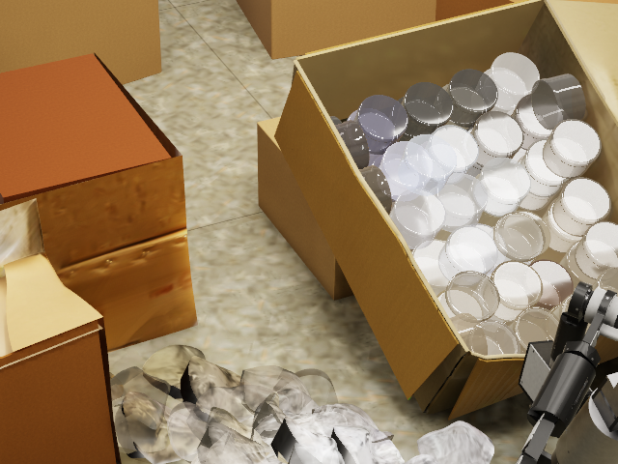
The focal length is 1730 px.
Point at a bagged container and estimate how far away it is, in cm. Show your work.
Position in the image: (469, 450)
Endpoints: (417, 442), (492, 442)
Size in pixels = 492 - 417 = 75 px
Real size ≈ 12.0 cm
Depth = focal length × real size / size in pixels = 1730 × 12.0 / 75 = 276.8 cm
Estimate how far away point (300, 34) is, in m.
4.044
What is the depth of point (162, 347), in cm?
316.8
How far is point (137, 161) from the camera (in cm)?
299.7
